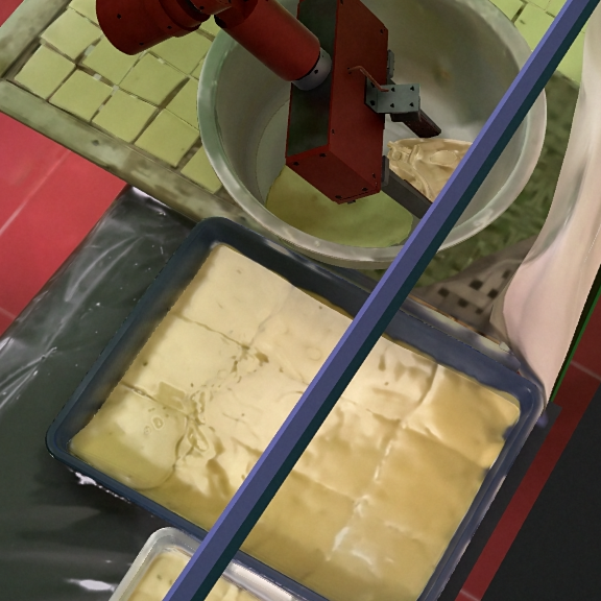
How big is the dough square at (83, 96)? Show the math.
Actual size ≈ 4.3 cm
Edge pixels: (62, 84), (101, 106)
Apparent size = √((101 − 62)² + (106 − 84)²) = 45 px
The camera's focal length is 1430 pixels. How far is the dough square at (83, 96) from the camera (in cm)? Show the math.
Depth = focal length × actual size / apparent size = 1430 × 4.3 / 45 = 136.6 cm
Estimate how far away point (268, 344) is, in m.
1.232
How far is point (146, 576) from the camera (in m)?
1.127
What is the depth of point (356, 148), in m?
1.138
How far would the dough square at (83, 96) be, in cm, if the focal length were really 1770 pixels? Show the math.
Depth = focal length × actual size / apparent size = 1770 × 4.3 / 45 = 169.1 cm
